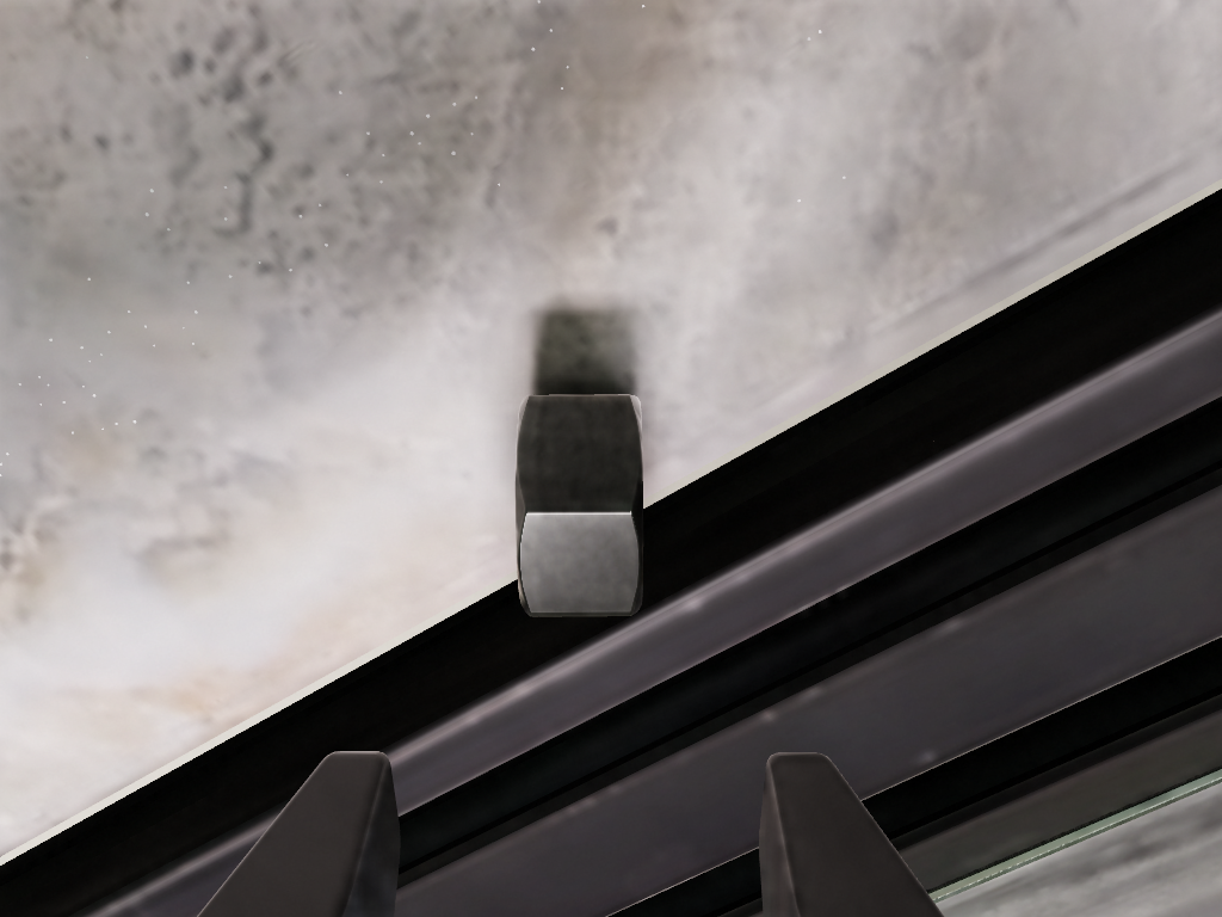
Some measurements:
Q1. Sanity check: how long is the black fastener really? Answer in centimeters.
A1. approximately 2.0 cm

Q2. the depth at the black fastener? Answer in centimeters.
A2. approximately 11.1 cm

Q3. In the real world, how wide is the black fastener? Answer in centimeters.
A3. approximately 1.1 cm

